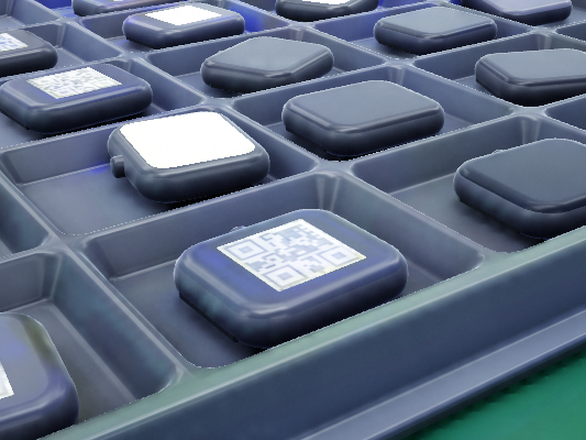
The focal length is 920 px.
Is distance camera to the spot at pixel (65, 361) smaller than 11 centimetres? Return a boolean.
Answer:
False
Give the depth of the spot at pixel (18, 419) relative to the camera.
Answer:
~14.8 centimetres
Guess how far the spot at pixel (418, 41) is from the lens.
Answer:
~35.1 centimetres
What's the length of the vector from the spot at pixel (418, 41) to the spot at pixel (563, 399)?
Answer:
~19.8 centimetres
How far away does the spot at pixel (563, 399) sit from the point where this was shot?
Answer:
~18.3 centimetres
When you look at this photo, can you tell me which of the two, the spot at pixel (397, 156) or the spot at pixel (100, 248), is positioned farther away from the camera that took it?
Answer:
The spot at pixel (397, 156)
